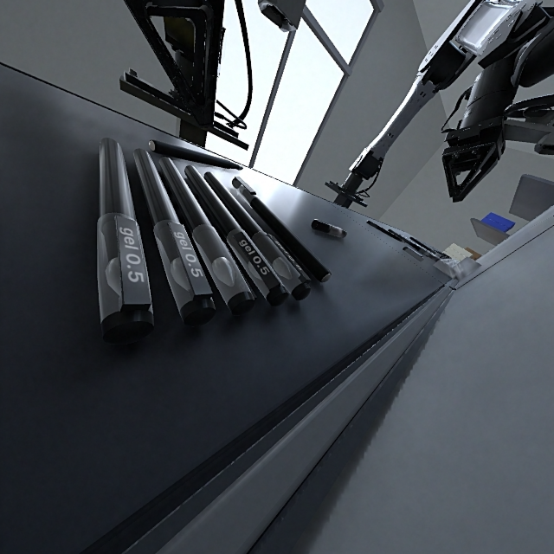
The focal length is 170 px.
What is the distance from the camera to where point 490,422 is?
0.102 feet

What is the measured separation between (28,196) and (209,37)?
0.153 metres

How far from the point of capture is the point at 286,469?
3.8 centimetres

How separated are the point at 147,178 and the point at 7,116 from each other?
9.1 cm

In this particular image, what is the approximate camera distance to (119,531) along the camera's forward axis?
28mm

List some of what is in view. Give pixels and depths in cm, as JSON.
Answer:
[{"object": "black pen", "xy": [113, 180], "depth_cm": 7.5}]

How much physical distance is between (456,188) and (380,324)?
0.386 meters

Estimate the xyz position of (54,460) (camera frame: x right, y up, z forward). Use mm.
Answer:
(-37, -30, 28)

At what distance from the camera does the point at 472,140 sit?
0.288 m

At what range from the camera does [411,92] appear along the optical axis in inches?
19.71

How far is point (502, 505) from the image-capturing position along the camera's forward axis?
0.020 m

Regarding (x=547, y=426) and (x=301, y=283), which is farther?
(x=301, y=283)

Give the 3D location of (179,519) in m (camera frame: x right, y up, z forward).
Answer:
(-0.016, -0.041, 0.029)

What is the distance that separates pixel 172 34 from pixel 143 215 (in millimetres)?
416

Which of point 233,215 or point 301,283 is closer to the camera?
point 301,283

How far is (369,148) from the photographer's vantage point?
617mm

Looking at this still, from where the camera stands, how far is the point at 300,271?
83 mm

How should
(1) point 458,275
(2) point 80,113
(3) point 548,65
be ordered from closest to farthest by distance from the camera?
1. (2) point 80,113
2. (3) point 548,65
3. (1) point 458,275
